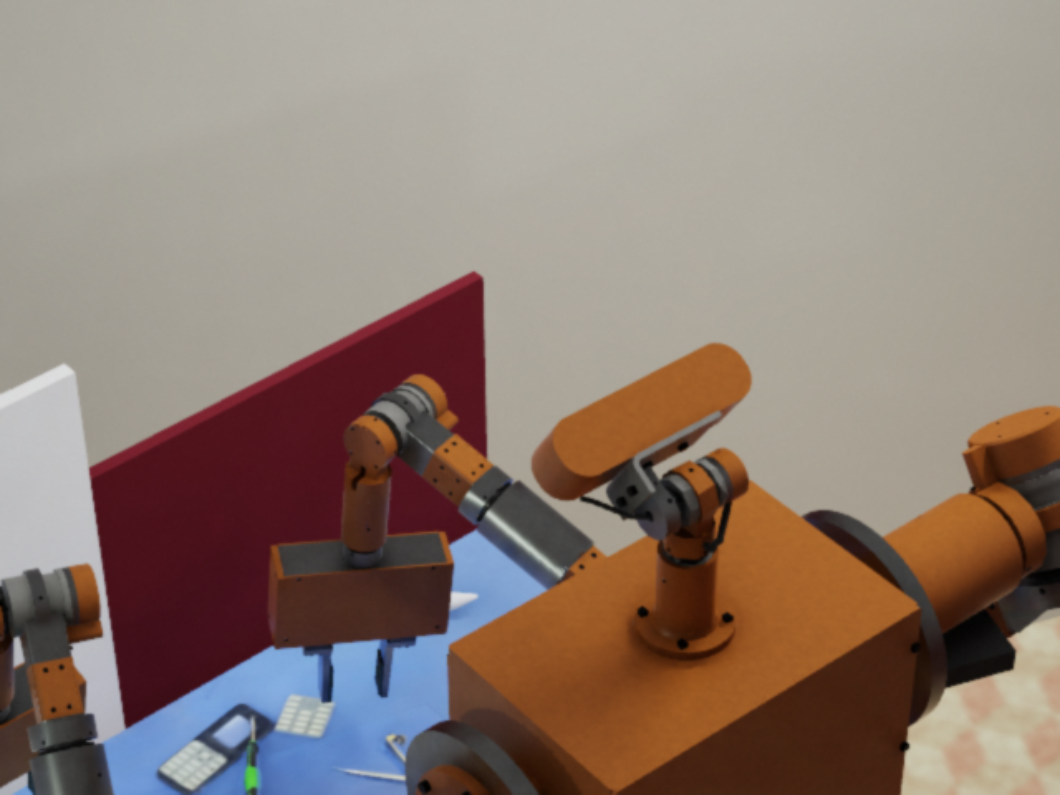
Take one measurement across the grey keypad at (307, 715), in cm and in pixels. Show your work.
Real size ≈ 4.3 cm
Opposite edges: (283, 711), (327, 719)
Size in the image = √((327 - 283)² + (719 - 711)²) = 45 px
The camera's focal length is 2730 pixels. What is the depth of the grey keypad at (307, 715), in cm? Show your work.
Depth = focal length × real size / size in the image = 2730 × 4.3 / 45 = 260.9 cm
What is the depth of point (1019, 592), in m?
2.041
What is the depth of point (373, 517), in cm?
235.7
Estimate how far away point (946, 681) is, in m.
1.967
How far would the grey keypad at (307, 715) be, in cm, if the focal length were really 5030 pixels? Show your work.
Depth = focal length × real size / size in the image = 5030 × 4.3 / 45 = 480.6 cm
